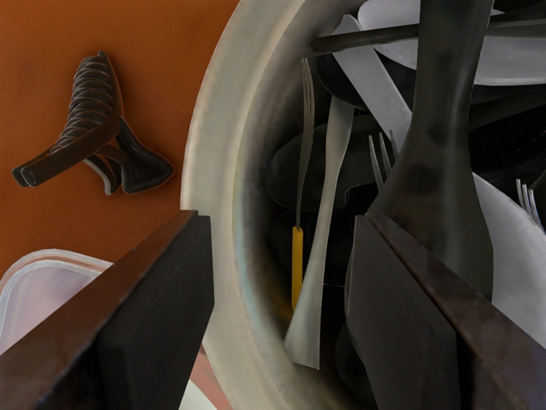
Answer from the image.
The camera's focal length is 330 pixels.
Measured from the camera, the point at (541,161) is 15.2 centimeters away.
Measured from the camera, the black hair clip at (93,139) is 15.0 centimeters away.
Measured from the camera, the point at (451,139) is 11.5 centimeters away.
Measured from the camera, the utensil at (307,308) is 14.2 centimeters away.
